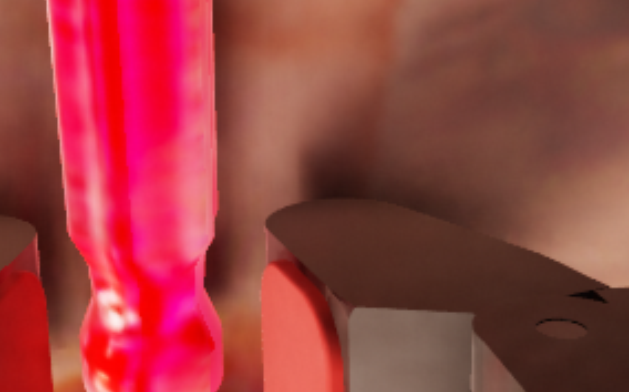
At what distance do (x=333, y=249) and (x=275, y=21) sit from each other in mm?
40

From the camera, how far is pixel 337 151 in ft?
0.658

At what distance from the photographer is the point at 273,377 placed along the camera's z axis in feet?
0.607

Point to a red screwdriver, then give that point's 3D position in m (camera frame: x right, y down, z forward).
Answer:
(147, 198), at (-0.025, 0.000, 0.168)

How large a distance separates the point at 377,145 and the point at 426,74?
0.049ft

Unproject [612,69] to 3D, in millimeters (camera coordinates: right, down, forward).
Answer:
(50, -21, 200)

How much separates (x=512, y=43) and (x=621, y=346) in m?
0.070

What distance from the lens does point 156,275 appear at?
17.7cm

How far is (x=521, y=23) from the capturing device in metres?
0.195

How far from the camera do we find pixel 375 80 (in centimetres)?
19.6

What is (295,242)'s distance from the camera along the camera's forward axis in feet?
0.592

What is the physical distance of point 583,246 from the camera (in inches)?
8.38

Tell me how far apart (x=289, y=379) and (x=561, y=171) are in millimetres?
64

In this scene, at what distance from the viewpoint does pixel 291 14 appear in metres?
0.190

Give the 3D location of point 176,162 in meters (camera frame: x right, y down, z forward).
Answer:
(-0.020, -0.005, 0.169)
